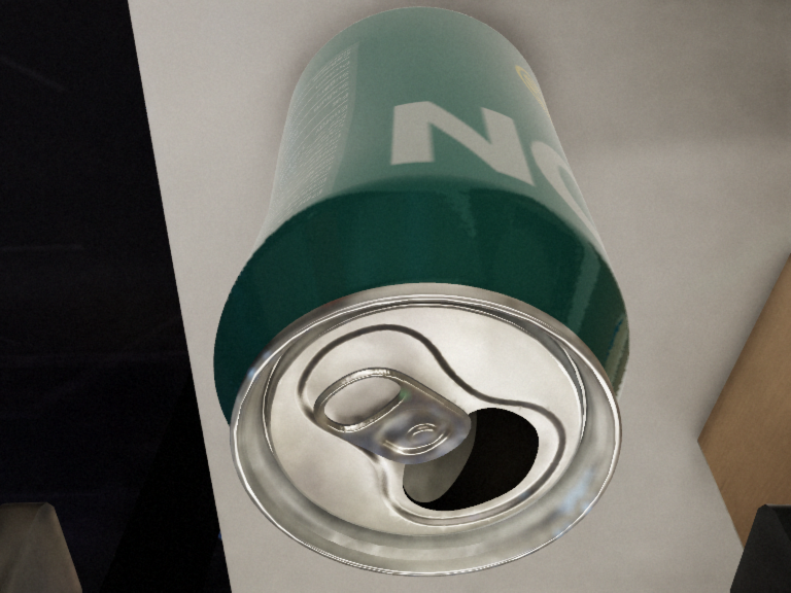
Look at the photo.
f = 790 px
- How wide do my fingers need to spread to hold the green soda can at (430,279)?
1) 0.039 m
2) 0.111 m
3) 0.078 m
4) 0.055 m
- 4
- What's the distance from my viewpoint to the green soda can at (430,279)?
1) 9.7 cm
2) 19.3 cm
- 1
